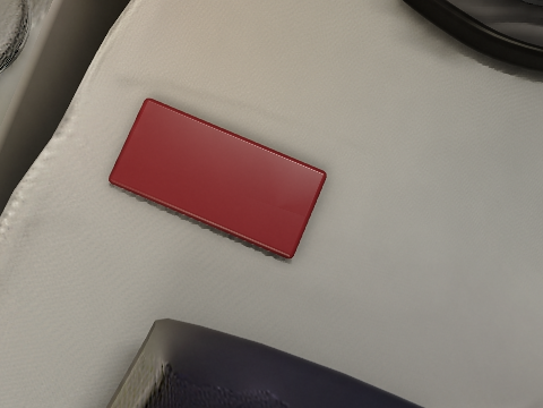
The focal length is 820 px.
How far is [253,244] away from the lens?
23.79 inches

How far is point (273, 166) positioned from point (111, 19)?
435 mm

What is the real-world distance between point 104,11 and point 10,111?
0.736ft

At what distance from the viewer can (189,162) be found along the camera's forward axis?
0.61 metres

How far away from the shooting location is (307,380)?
53.3cm

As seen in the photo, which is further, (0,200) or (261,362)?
(0,200)

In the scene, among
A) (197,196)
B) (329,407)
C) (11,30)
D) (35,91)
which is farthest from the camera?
(35,91)

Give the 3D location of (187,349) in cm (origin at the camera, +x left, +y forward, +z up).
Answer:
(5.5, 53.2, -9.5)

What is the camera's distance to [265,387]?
529mm

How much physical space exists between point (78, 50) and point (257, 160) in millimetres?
350

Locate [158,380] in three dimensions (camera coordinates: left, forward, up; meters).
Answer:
(0.072, 0.520, -0.112)

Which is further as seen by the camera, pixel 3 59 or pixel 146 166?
pixel 3 59

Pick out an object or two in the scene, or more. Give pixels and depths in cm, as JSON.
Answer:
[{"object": "red rectangular block", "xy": [251, 201], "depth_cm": 60.6}]

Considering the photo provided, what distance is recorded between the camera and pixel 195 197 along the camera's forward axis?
60.4cm

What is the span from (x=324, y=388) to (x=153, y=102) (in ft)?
0.81

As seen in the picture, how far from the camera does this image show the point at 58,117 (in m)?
0.88

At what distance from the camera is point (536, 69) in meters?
0.64

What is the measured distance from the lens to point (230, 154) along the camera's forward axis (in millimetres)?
611
